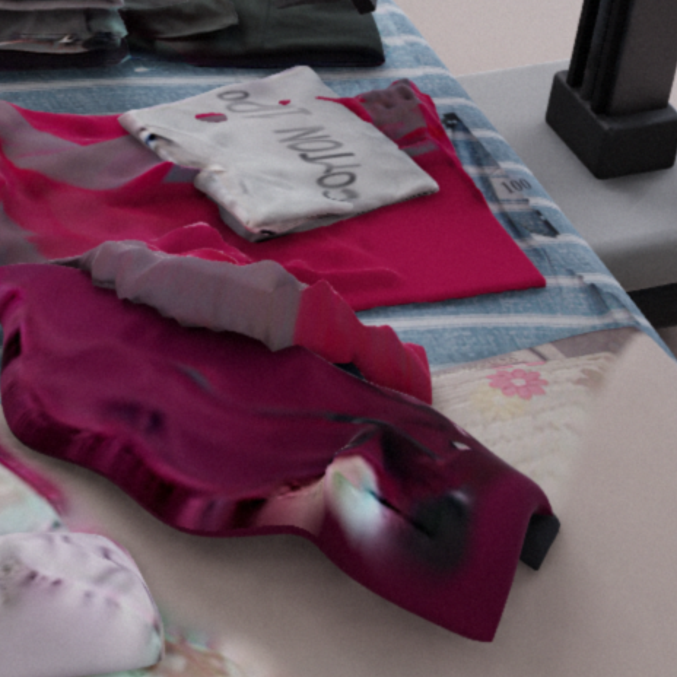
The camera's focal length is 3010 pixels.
What's the 3D distance the dark gray folded garment at 105,24 to the maroon garment at 310,429? Answer in m.
Answer:
0.85 m
Taking depth into account, what's the distance between the spot at pixel 380,614 and the lilac crumpled cloth at 60,620? Answer in m.
Answer:
Approximately 0.35 m.
How far is the lilac crumpled cloth at 60,620 from me, looking through this camera? Answer in m.
Answer:
About 2.79 m.
Compute the norm of the vector from the spot at pixel 9,175 to the spot at pixel 159,470. Answer in m.
Answer:
It comes to 0.61 m.
